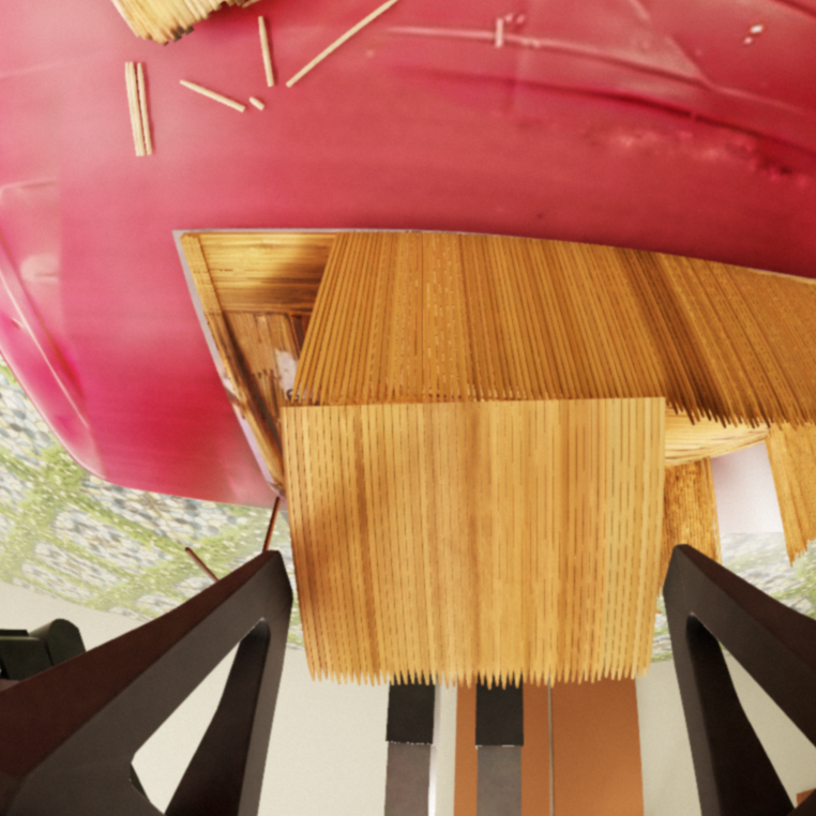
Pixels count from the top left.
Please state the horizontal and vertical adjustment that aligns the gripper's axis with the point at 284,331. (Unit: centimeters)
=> 6.6 centimeters to the left / 2.2 centimeters up.
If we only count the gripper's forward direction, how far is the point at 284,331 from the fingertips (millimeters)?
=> Approximately 90 millimeters.
